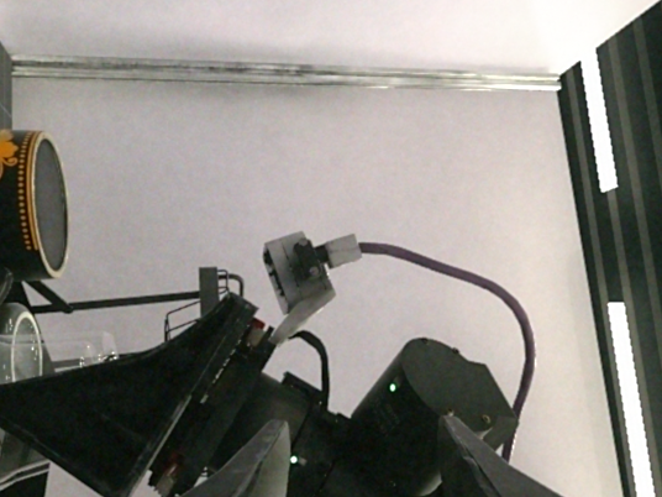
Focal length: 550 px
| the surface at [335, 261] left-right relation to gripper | Left |
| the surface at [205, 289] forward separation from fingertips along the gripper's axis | 12 inches |
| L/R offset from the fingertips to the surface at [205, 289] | Left 6 inches |
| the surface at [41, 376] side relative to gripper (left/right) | Left |
